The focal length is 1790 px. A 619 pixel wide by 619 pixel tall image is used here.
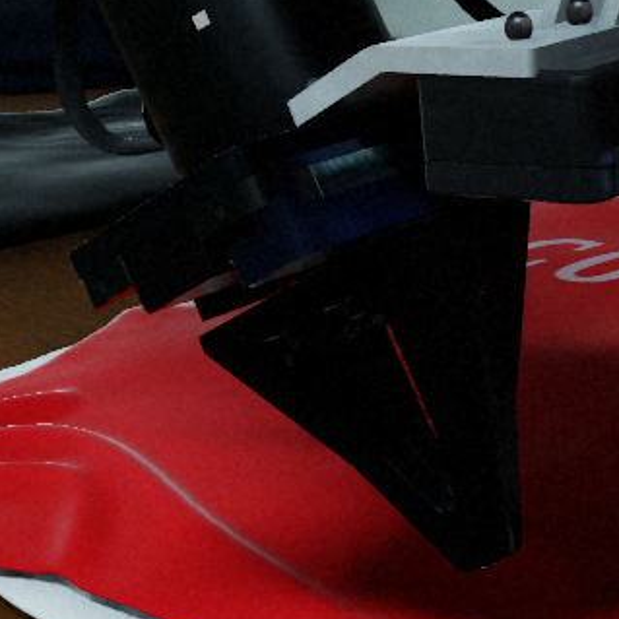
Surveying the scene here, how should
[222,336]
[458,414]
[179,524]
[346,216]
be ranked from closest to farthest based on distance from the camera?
[346,216], [458,414], [222,336], [179,524]

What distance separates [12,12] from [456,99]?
102.9 cm

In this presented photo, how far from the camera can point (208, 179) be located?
0.352 metres

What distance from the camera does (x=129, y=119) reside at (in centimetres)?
114.6

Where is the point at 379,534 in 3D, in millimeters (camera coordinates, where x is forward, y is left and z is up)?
(507, -20, -64)

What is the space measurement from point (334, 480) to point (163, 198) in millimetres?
196

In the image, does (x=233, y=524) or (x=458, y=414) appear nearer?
(x=458, y=414)

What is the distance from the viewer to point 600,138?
0.318 metres

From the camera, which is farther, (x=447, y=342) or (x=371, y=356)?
(x=371, y=356)

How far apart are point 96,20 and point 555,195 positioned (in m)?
1.027

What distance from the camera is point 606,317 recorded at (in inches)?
26.31

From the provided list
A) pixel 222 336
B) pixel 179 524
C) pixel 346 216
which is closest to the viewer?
pixel 346 216

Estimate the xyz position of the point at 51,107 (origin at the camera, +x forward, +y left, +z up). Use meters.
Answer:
(1.240, 0.179, 0.140)

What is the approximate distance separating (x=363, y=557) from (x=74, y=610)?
3.23 inches

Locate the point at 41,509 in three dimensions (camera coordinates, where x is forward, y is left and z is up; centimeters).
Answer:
(54.9, 8.2, -6.1)

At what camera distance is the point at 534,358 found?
0.629 meters

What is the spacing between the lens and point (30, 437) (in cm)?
58.8

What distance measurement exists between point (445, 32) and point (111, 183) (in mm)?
633

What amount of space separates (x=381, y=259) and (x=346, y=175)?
0.019m

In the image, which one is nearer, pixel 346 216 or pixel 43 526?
pixel 346 216

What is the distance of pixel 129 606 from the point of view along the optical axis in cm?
49.0

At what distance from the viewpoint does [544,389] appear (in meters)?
0.600

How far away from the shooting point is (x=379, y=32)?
0.392 metres
